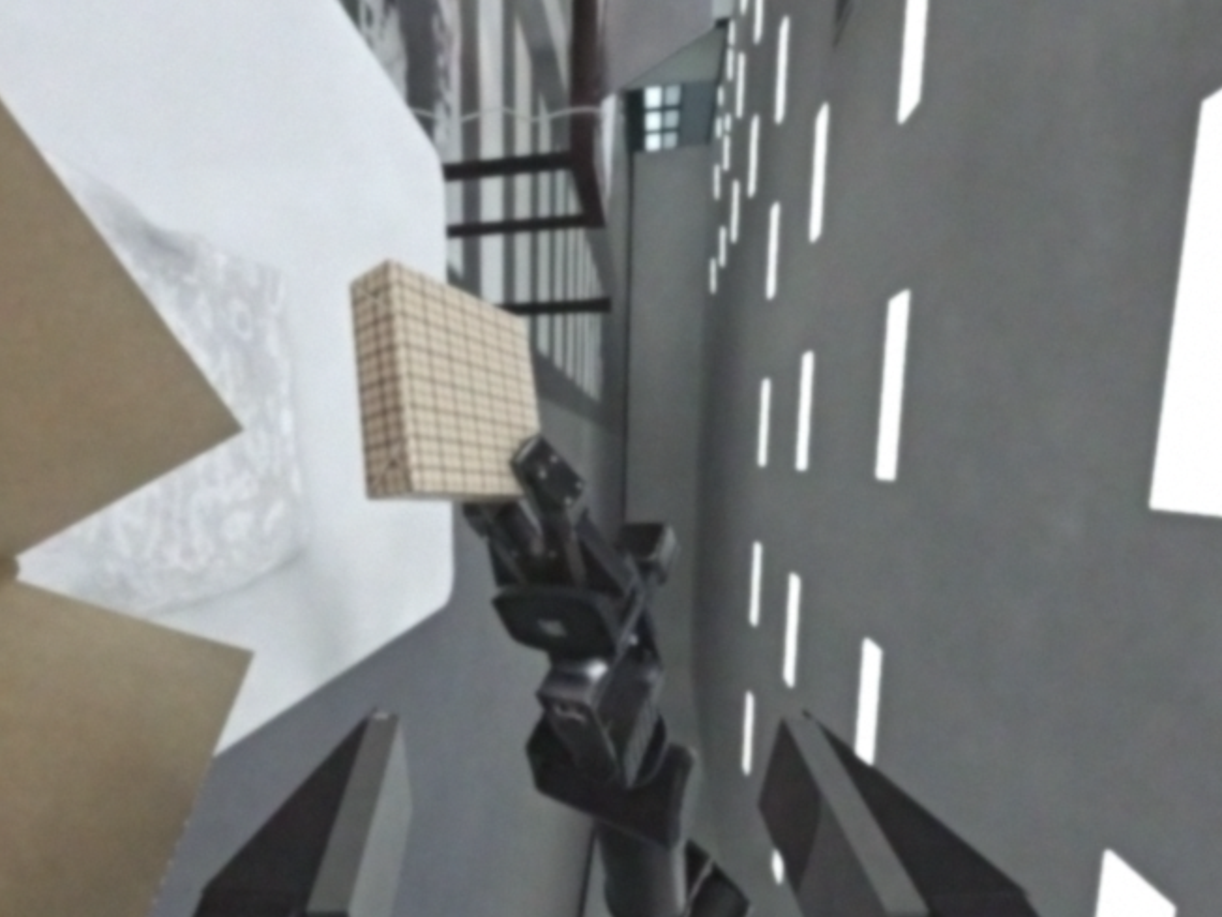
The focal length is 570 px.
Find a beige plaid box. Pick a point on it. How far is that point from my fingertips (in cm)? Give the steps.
Where the fingertips would meet: at (585, 731), depth ≈ 12.7 cm
Beige plaid box: at (467, 434), depth ≈ 27.5 cm
Forward = object depth - fingertip depth = 27.5 - 12.7 = 14.8 cm
Right of the fingertips ≈ -4.2 cm
Down from the fingertips ≈ -8.7 cm
Total distance = sqrt(forward^2 + right^2 + down^2) = sqrt(14.8^2 + (-4.2)^2 + (-8.7)^2) = 17.7 cm
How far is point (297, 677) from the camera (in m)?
0.450
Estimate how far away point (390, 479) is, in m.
0.250
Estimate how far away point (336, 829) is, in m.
0.091
